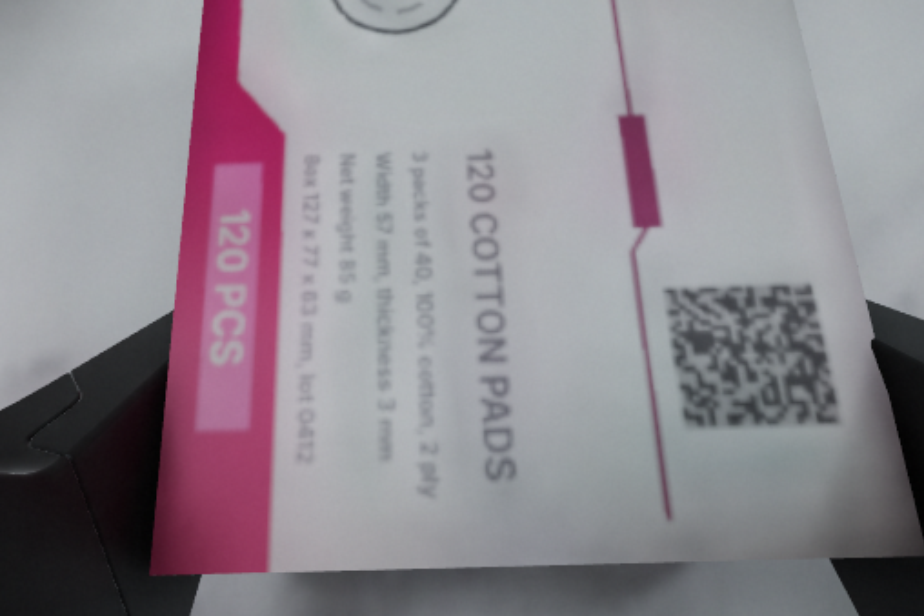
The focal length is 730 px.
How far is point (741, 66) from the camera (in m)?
0.09
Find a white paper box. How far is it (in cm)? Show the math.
Pixel: (595, 315)
Opposite edges: (182, 224), (843, 208)
Size in the image = sqrt((843 - 182)**2 + (224 - 208)**2) = 661 px
True size ~ 7.6 cm
Depth = focal length * true size / size in the image = 730 * 7.6 / 661 = 8.4 cm
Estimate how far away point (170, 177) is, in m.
0.16
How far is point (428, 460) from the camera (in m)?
0.07
